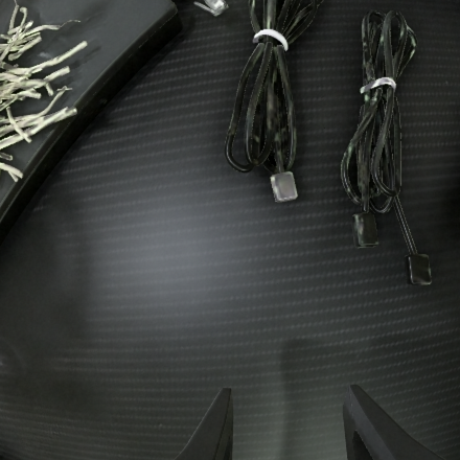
### L/R offset to the surface at column 354, row 102 from the tips?
Right by 3.9 centimetres

### Let me know the depth of the surface at column 354, row 102.
16.4 centimetres

### What is the current distance between the fingertips and the surface at column 277, row 124?
11.1 centimetres

### What's the forward offset of the surface at column 182, row 375 from the fingertips along the tool axis?
4.6 centimetres

### Please say whether the surface at column 182, row 375 lies to the right of the robot's hand.
No

